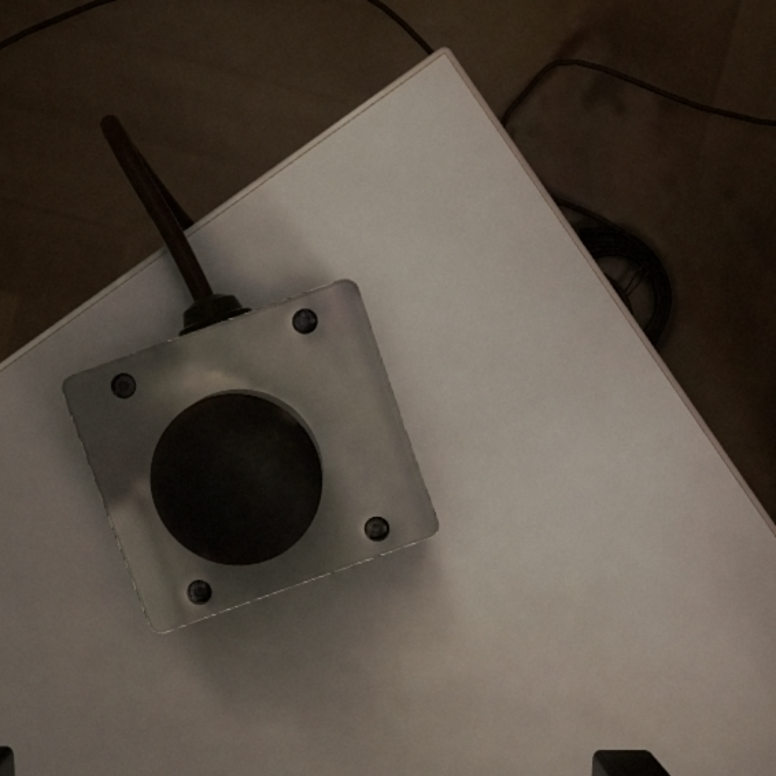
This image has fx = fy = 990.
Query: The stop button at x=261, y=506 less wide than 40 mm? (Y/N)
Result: N
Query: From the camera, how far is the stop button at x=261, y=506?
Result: 209 mm
